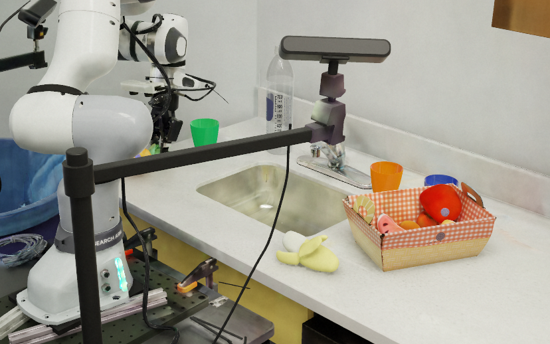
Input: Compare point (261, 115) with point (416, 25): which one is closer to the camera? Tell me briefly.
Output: That would be point (416, 25).
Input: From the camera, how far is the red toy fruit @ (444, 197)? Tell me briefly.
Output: 1.68 m or so.
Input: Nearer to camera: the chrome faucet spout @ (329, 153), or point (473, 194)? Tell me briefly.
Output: Point (473, 194) is in front.
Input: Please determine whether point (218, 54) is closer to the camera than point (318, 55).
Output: no
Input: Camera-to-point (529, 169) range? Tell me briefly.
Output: About 1.84 m.
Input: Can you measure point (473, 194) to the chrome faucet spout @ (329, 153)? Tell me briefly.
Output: Roughly 0.39 m.
